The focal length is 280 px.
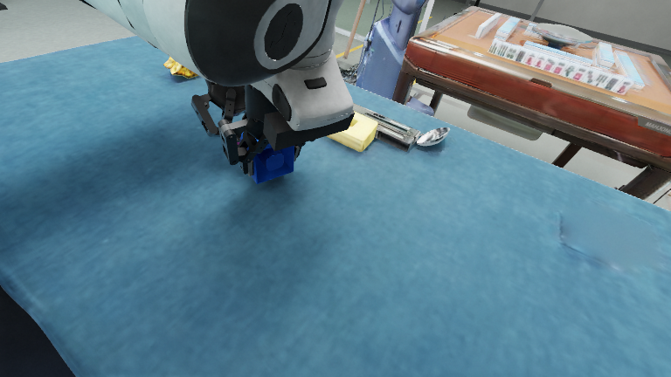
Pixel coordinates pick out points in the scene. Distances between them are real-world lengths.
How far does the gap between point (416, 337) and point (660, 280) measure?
40.7 centimetres

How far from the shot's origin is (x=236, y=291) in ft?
1.067

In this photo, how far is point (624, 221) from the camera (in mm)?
499

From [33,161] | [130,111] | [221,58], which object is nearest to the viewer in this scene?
[221,58]

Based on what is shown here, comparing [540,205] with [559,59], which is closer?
[540,205]

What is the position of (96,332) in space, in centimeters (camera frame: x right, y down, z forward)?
(-23.9, 14.4, 27.9)

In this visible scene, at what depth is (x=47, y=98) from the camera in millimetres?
537

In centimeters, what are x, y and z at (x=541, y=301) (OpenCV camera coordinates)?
(27.0, 14.8, 36.6)

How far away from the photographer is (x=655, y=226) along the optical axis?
0.499 m

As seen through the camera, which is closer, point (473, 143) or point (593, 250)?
point (593, 250)

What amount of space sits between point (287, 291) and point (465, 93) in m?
1.041

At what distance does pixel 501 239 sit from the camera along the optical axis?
0.432 m

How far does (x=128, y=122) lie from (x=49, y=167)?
142 millimetres

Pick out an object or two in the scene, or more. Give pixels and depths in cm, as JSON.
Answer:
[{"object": "mahjong tiles", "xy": [619, 85], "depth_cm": 93.9}, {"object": "silver metal ladle", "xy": [435, 137], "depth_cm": 60.0}]

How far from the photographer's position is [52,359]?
42.6cm

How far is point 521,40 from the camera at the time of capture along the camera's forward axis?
127.5 centimetres

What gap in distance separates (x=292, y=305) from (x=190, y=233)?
169 millimetres

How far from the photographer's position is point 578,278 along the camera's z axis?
1.308ft
